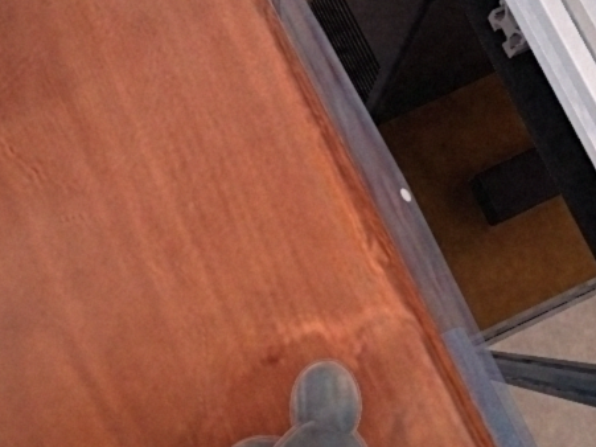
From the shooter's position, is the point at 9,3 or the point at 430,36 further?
the point at 430,36

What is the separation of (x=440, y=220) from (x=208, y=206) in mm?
546

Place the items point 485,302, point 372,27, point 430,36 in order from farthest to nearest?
point 485,302
point 372,27
point 430,36

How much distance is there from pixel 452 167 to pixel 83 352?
1.949 ft

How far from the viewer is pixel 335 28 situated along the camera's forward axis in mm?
635

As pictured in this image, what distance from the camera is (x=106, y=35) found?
0.208 m

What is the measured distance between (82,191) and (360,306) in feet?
0.319

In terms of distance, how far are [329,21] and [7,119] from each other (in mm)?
496

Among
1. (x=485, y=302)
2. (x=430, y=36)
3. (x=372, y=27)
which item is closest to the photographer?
(x=430, y=36)

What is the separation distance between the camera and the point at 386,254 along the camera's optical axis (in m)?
0.202

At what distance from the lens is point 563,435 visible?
0.841 metres

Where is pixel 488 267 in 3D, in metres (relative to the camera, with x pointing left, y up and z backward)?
(-0.215, -0.050, -0.705)

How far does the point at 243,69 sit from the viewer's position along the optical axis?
20.8 centimetres

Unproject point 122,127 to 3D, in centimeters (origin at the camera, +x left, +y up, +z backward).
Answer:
(5.8, 3.2, -20.4)

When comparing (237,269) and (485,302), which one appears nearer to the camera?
(237,269)

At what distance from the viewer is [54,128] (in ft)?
0.665

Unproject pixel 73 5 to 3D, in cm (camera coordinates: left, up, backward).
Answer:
(7.6, 7.4, -21.0)

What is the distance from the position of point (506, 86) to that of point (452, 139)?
1.591 ft

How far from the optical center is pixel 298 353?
0.195 meters

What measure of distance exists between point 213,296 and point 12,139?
0.084 meters

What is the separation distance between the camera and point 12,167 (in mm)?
200

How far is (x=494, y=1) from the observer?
0.252 m

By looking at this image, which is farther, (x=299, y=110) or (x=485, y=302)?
(x=485, y=302)
